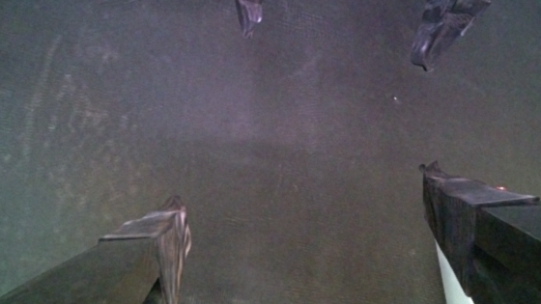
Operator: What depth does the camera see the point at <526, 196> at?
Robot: 4.8 in
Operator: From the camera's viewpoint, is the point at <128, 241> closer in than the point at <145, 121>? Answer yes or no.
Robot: yes
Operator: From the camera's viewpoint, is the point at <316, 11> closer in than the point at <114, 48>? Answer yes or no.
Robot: no
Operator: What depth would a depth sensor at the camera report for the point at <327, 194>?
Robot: 12.8 in
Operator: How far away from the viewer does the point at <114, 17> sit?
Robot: 13.0 in
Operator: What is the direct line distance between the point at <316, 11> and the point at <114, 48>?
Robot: 5.4 in
